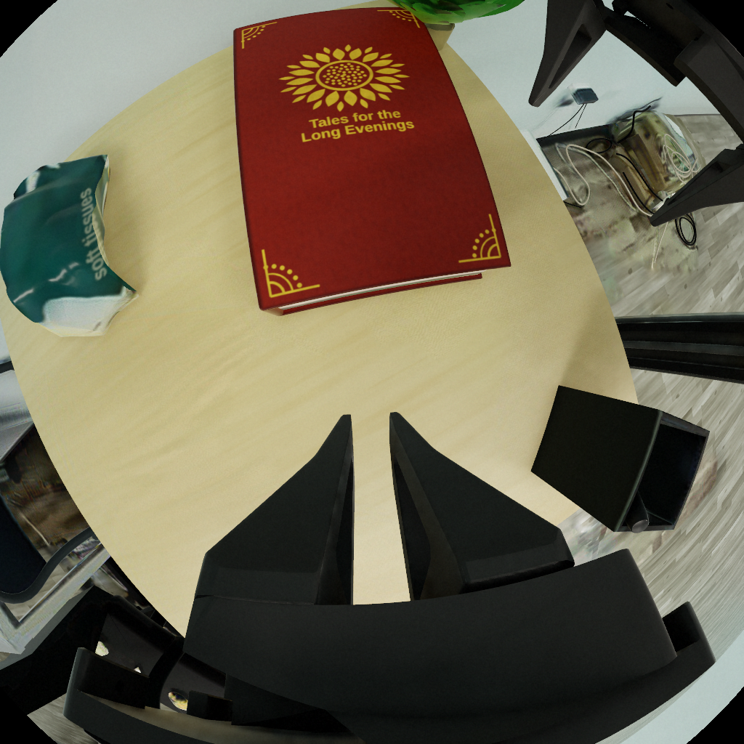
Compute the distance along the gripper's forward axis from the finger tips to the black pen holder at [647, 441].
Answer:
Approx. 1.5 centimeters
Of the spot at pixel [91, 267] and the thick red book at [395, 156], which is nearer to your fingertips?
Answer:
The thick red book at [395, 156]
How far forward is the spot at pixel [336, 182], measured from the fingertips along where the gripper points?
Answer:
Approx. 14.2 centimeters
Would the tool's pointing direction hit within 3 centimeters of the spot at pixel [336, 182]?
Answer:
No
The black pen holder at [647, 441], relative to the gripper: left side or right side?
Answer:
Right
sideways offset the spot at pixel [262, 35] vs gripper
Answer:
8.2 centimeters to the left
What depth would a depth sensor at the camera report for the spot at pixel [262, 35]?
Answer:
Approx. 17.3 centimeters
